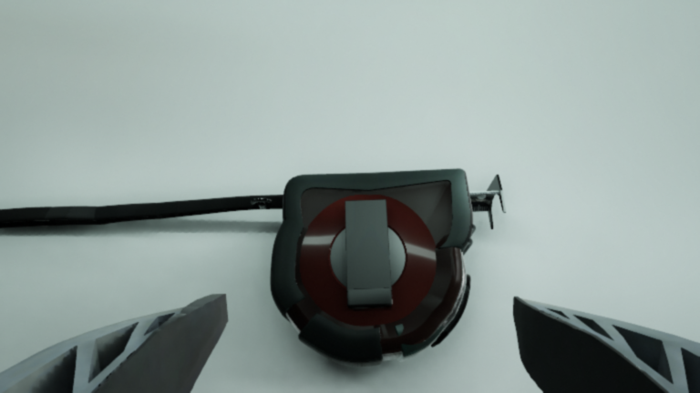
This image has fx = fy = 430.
Question: Which side of the fingers is the spot at x=450, y=145 on, and how far over? Roughly is fine. Reply in plain English.
Answer: Taken left-right from the claw, the spot at x=450, y=145 is located 2 in to the right.

Question: how far forward along the gripper's pointing direction is the tape measure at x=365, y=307 relative to the finger tips
Roughly is fine. Reply in plain English.
Answer: The axial distance from the jaws to the tape measure is 2 in.

Question: What translation, sideways and vertical only, points the jaws at the spot at x=400, y=43? Roughly is fine. Reply in plain English.
Answer: To aim the arm at the spot at x=400, y=43, jog it 1 in to the right and 4 in up.

